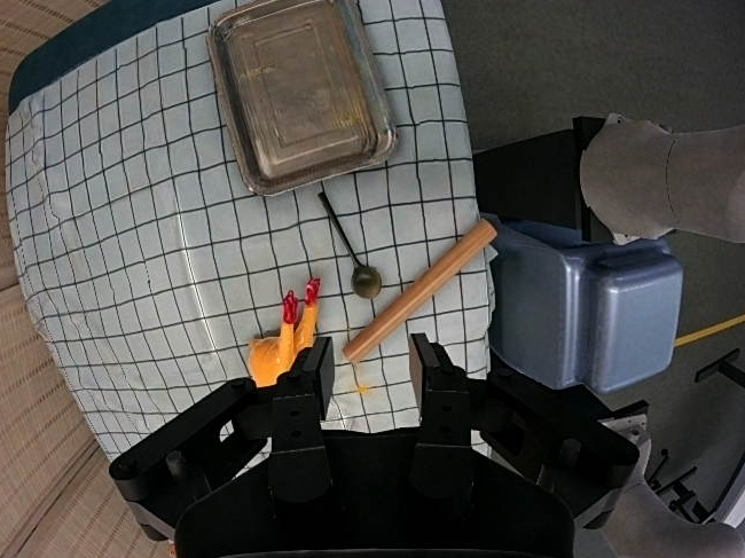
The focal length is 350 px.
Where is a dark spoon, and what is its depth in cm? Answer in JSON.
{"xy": [368, 285], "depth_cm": 41.3}
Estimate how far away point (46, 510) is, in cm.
40.5
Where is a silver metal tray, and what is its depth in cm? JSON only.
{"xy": [347, 110], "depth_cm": 35.2}
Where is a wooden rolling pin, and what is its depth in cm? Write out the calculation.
Location: (368, 337)
Opposite edges: (347, 359), (491, 224)
Size in the image = √((491 - 347)² + (359 - 224)²) = 197 px
Physical size ≈ 23.6 cm
Depth = focal length × physical size / size in the image = 350 × 23.6 / 197 = 41.9 cm
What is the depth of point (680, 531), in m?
0.249
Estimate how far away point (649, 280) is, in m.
0.407
